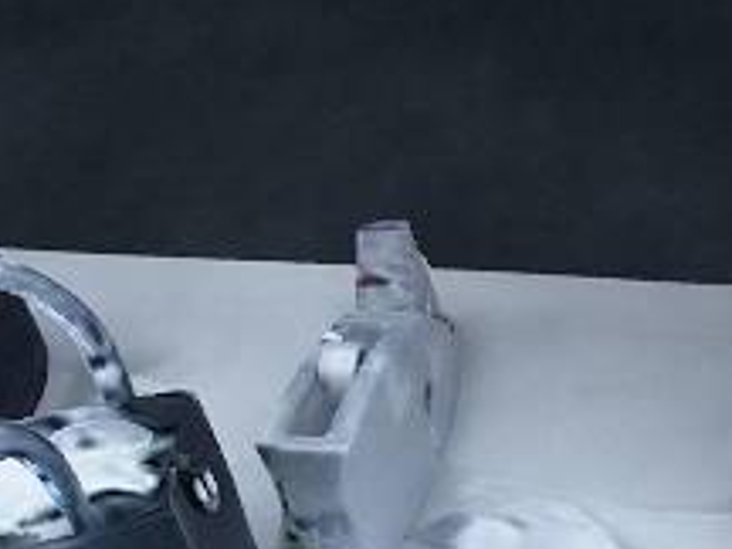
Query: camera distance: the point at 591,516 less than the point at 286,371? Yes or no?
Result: yes
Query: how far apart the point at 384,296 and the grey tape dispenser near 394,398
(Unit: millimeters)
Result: 97 mm
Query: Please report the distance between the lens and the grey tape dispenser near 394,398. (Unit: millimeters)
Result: 1013 mm
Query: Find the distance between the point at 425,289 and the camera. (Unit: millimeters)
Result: 1103 mm
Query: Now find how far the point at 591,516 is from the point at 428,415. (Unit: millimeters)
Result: 119 mm
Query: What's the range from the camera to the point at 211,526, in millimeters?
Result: 915 mm
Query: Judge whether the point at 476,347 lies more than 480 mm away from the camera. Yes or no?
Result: yes
